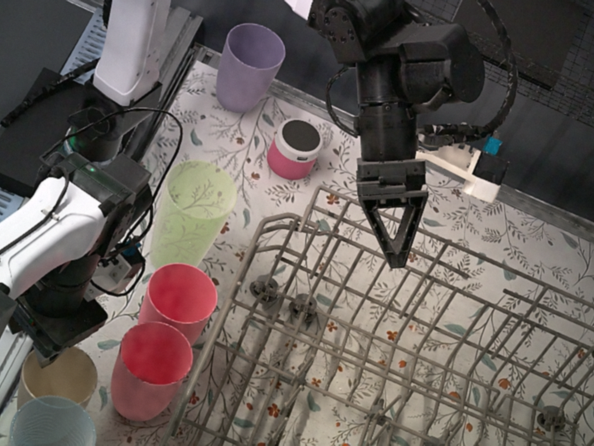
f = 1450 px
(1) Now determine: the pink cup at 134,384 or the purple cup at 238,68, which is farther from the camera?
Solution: The purple cup
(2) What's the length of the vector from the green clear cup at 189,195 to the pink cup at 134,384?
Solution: 28 centimetres
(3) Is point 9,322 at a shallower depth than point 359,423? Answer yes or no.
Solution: Yes
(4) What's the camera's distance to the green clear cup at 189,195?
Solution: 171 centimetres
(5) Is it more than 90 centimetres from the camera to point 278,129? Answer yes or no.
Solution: Yes
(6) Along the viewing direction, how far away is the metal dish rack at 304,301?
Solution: 172 centimetres
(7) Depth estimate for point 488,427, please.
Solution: 174 centimetres
